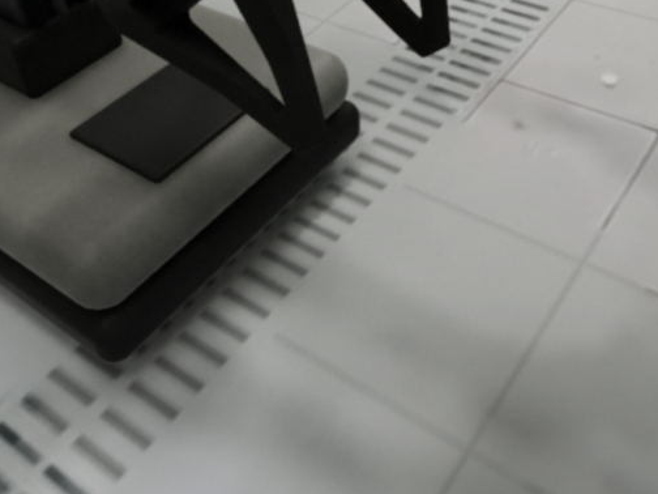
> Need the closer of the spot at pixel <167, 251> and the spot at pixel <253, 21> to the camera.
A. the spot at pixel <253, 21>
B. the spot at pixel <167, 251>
A
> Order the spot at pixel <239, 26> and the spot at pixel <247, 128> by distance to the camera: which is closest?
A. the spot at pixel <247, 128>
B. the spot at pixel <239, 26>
A
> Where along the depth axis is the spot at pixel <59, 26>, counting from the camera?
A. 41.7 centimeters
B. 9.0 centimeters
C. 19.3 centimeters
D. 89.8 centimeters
D
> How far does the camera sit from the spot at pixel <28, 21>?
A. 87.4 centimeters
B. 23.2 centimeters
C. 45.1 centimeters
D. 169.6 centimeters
A
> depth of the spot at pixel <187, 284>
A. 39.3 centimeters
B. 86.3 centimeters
B
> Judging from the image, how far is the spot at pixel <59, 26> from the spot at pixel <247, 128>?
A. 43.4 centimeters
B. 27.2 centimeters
B
